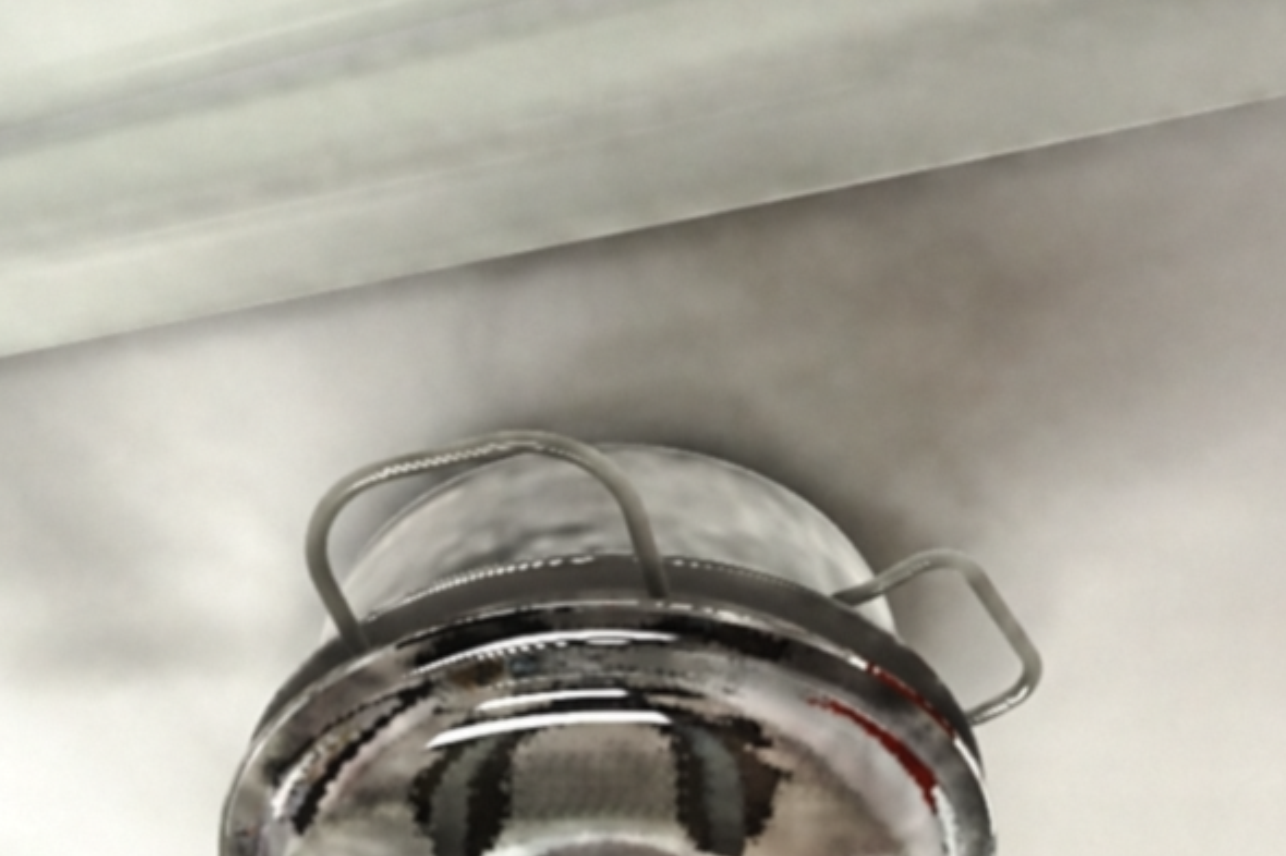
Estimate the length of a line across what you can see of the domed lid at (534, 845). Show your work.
True size ~ 9.4 cm
Opposite edges: (227, 845), (993, 845)
Apparent size = 993 - 227 = 766 px
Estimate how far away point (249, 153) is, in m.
0.111
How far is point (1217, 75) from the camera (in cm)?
9.8
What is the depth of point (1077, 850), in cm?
21.2
